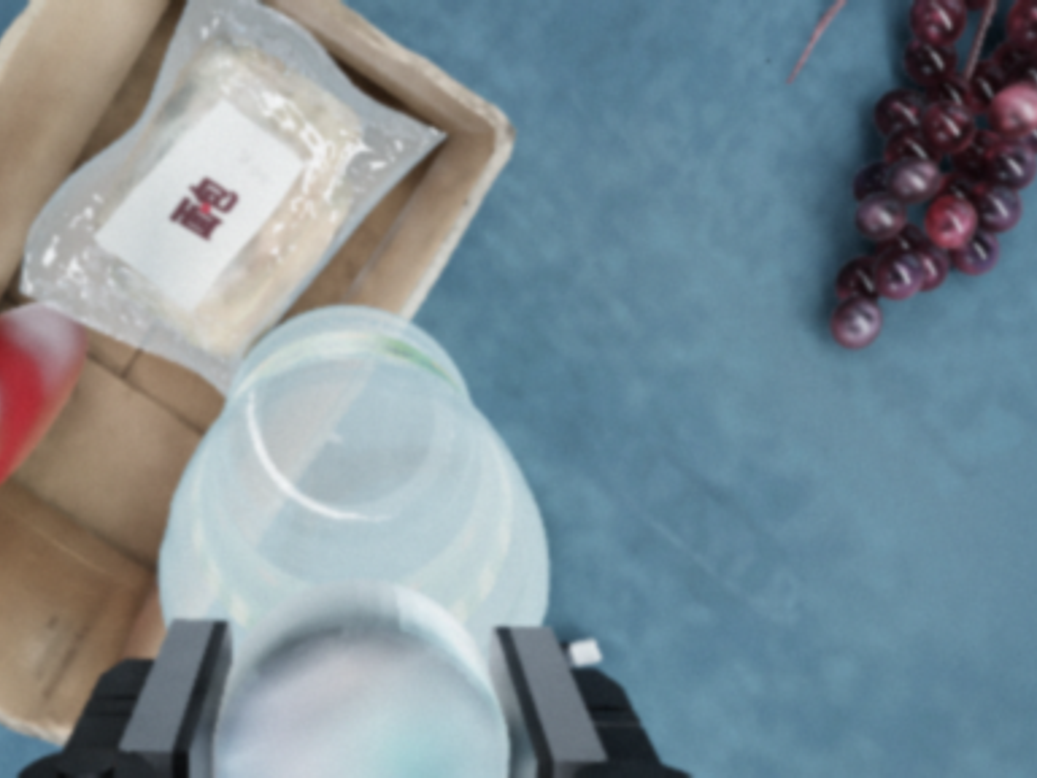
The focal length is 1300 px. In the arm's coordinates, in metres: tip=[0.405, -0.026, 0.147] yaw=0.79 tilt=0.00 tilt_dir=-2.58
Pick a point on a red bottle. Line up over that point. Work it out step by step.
Red bottle: at (25, 363)
Where the gripper would land: (360, 522)
Gap right in the image ≈ -0.116 m
Gap up in the image ≈ -0.011 m, ignoring height (the point only appears above the landing spot because of the viewpoint)
Image right, in the arm's axes = (cos(yaw), sin(yaw)) = (cos(0.79), sin(0.79)) = (0.704, 0.710)
Image up, in the arm's axes = (-sin(yaw), cos(yaw)) = (-0.710, 0.704)
Move = gap right × image right + gap up × image up = -0.116 × (0.704, 0.710) + (-0.011) × (-0.710, 0.704) = (-0.074, -0.090) m
Target = tip + move = (0.405, -0.026) + (-0.074, -0.090) = (0.331, -0.116) m
Length of the move = √((-0.074)² + (-0.090)²) = 0.117 m
Lined up before moving (within 0.02 m)? 0.117 ≥ 0.02, so no
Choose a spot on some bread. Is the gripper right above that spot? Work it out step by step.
Bread: at (249, 225)
Where the gripper would land: (360, 522)
Gap right in the image ≈ -0.042 m
Gap up in the image ≈ 0.036 m
Image right, in the arm's axes = (cos(yaw), sin(yaw)) = (cos(0.79), sin(0.79)) = (0.704, 0.710)
Image up, in the arm's axes = (-sin(yaw), cos(yaw)) = (-0.710, 0.704)
Move = gap right × image right + gap up × image up = -0.042 × (0.704, 0.710) + 0.036 × (-0.710, 0.704) = (-0.055, -0.004) m
Target = tip + move = (0.405, -0.026) + (-0.055, -0.004) = (0.350, -0.030) m
Length of the move = √((-0.055)² + (-0.004)²) = 0.055 m
Lined up (within 0.02 m)? 0.055 ≥ 0.02, so no
